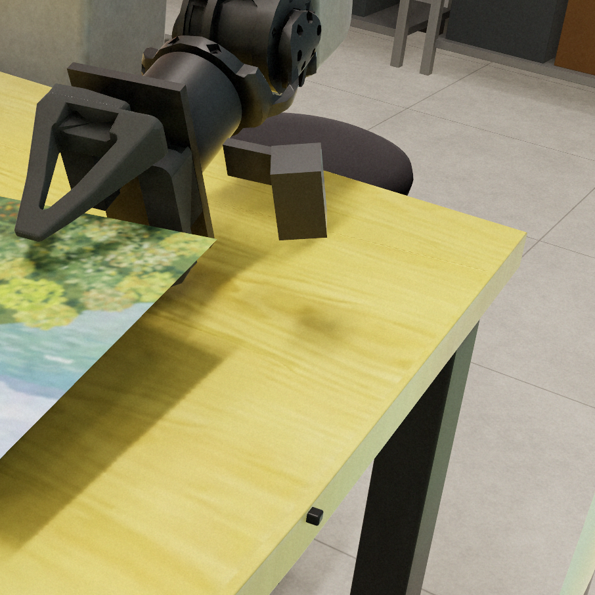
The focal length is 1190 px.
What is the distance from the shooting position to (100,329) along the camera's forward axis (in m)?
0.49

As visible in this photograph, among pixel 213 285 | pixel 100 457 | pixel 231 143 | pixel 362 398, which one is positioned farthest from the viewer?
pixel 213 285

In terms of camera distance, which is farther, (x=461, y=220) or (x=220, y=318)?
(x=461, y=220)

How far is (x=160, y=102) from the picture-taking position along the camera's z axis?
0.58 m

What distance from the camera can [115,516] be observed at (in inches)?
18.11

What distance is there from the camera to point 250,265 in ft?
2.19

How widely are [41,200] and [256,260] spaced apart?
0.17m

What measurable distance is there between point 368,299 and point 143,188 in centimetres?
14.0

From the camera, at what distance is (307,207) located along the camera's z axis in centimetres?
57.5

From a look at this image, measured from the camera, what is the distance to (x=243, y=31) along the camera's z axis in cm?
65.9

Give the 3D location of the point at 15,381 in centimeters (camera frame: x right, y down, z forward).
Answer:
(-11.1, 3.3, 46.3)

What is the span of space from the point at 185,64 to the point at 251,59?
0.06m

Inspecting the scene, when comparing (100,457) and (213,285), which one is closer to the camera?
(100,457)

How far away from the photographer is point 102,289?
1.713ft

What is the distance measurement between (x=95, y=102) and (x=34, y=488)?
7.59 inches

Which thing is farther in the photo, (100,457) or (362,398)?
(362,398)

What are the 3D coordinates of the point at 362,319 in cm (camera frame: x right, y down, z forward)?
(3.4, 1.2, 62.7)

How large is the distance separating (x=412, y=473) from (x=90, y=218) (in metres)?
0.30

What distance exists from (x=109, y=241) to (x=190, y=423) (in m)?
0.10

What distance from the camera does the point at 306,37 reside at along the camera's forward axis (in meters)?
0.67

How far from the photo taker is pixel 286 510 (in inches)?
18.75

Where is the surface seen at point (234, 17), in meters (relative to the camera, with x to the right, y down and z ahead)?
(-0.035, -0.156, 0.661)

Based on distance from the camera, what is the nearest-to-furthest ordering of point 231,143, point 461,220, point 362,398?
1. point 362,398
2. point 231,143
3. point 461,220
